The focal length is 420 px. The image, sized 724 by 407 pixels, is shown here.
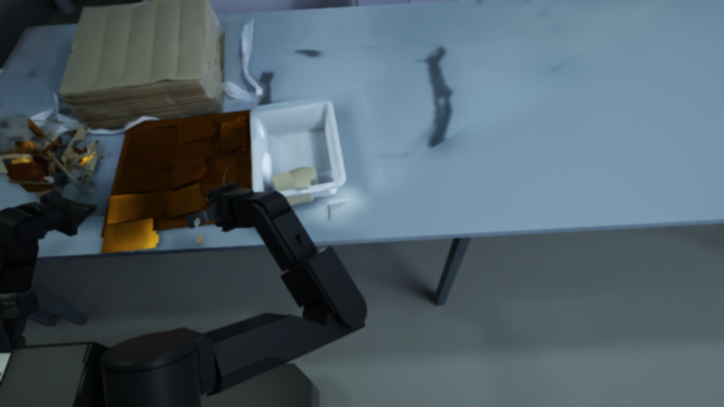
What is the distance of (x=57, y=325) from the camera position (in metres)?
1.765

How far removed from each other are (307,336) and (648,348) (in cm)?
153.0

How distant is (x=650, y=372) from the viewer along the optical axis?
1.583 m

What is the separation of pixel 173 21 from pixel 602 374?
1.994 metres

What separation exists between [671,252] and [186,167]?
1.995 metres

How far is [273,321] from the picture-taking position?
720mm

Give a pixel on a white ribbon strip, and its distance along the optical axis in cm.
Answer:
(250, 27), 157.6 cm

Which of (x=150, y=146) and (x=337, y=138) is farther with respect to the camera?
(x=150, y=146)

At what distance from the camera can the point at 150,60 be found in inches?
50.82

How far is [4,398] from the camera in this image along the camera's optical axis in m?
0.537

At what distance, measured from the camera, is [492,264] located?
1.837 m

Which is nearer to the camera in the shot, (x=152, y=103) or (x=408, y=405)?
(x=152, y=103)

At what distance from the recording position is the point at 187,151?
1.253m

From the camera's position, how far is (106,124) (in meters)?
1.331

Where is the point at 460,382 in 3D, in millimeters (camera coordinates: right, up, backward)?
(374, -682, -1588)

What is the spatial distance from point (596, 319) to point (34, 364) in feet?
5.938

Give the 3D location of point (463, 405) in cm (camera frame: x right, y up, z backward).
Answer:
(37.5, -74.8, -154.7)

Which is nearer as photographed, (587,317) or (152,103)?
(152,103)
